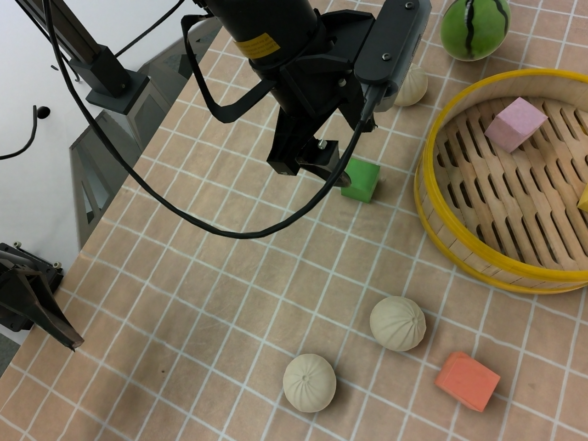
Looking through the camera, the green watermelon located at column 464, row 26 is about 16 inches away.
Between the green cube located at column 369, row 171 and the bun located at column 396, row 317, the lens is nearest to the bun.
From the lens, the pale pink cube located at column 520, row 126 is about 14 inches away.
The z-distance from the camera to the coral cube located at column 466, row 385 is 13 inches.
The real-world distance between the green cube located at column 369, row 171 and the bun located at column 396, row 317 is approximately 6 inches.
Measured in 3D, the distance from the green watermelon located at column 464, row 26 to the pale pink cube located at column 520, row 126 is 5 inches.
